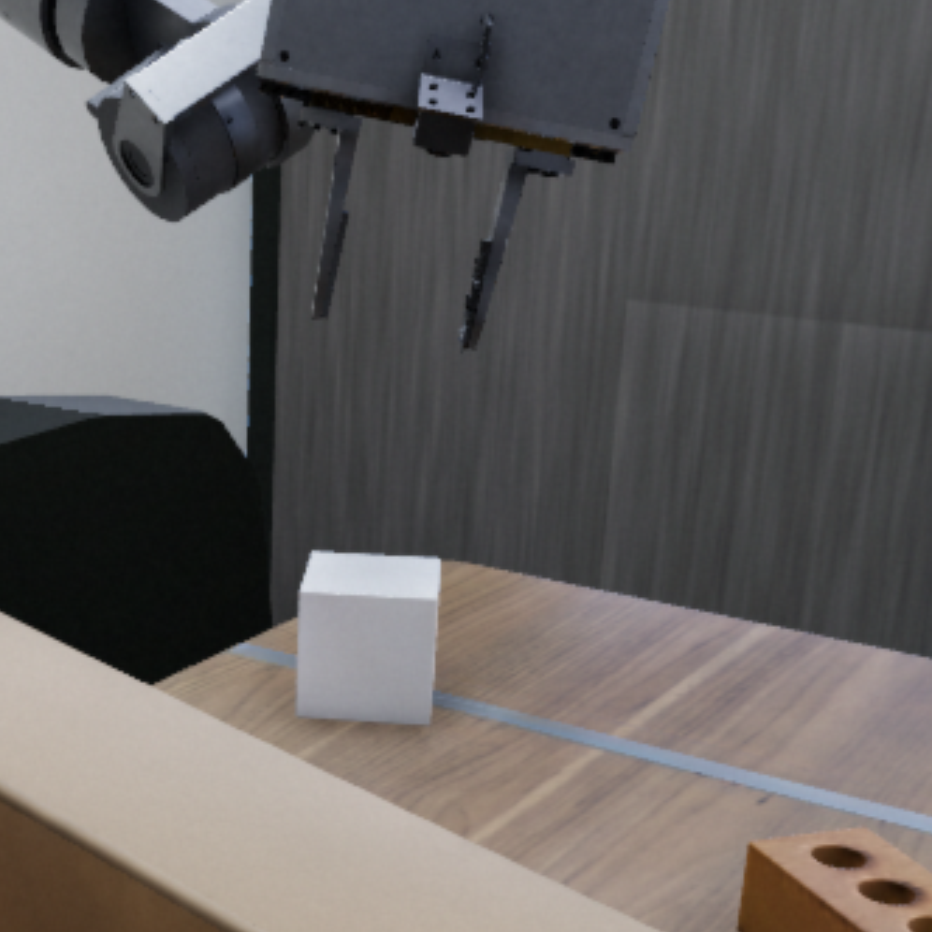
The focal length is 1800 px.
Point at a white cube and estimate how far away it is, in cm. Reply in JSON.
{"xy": [343, 610], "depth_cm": 85.4}
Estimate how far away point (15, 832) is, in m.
0.464
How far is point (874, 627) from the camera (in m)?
2.069
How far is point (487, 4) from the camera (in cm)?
76.1
